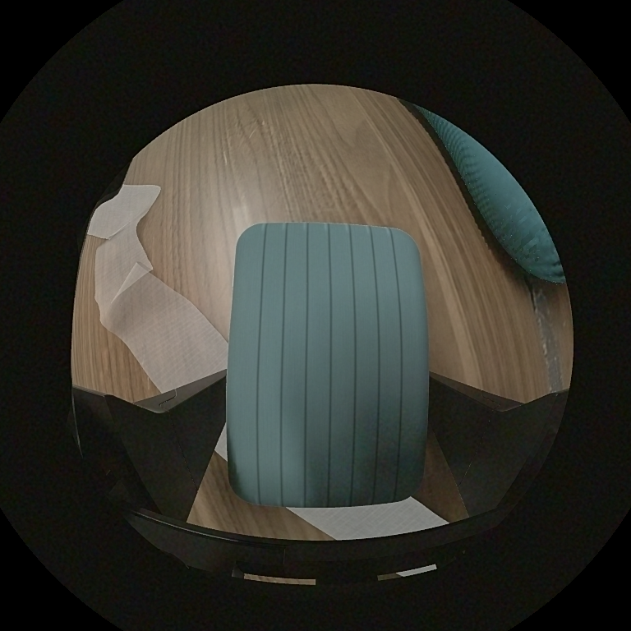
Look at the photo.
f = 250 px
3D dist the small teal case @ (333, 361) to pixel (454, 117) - 80 mm.
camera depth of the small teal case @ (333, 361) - 85 mm.
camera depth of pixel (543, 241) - 91 mm.
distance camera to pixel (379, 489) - 76 mm.
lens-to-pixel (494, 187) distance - 105 mm.
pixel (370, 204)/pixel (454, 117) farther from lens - Pixel (370, 204).
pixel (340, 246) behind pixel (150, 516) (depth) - 59 mm.
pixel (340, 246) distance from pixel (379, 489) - 93 mm.
